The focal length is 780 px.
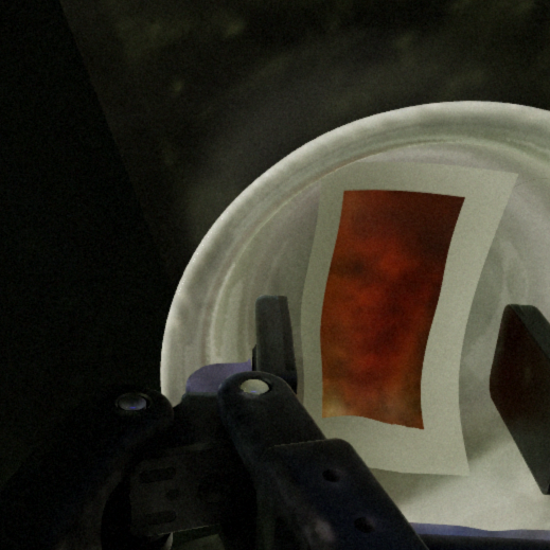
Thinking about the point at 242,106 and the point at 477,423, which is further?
the point at 477,423

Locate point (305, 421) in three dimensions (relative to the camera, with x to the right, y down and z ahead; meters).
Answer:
(0.004, 0.021, 0.114)

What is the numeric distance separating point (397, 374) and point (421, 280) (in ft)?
0.089

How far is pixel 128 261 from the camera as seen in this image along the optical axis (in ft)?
2.437

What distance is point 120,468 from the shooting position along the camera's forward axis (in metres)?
0.106

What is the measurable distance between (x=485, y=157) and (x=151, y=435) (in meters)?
0.114

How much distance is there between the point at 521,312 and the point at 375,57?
2.79 inches

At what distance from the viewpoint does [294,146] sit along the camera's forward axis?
198 millimetres

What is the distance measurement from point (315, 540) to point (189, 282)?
0.078 metres

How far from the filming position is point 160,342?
561 mm

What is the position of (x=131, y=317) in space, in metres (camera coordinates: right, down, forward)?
(-0.114, 0.034, 0.619)

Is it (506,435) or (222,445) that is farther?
(506,435)

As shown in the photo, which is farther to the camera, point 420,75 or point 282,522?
point 420,75

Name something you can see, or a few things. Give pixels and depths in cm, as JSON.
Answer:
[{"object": "sauce packet", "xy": [406, 294], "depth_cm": 20.3}]

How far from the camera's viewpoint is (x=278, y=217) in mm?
194

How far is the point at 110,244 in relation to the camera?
783 mm

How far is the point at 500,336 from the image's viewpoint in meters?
0.170

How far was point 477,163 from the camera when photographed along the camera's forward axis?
7.53 inches
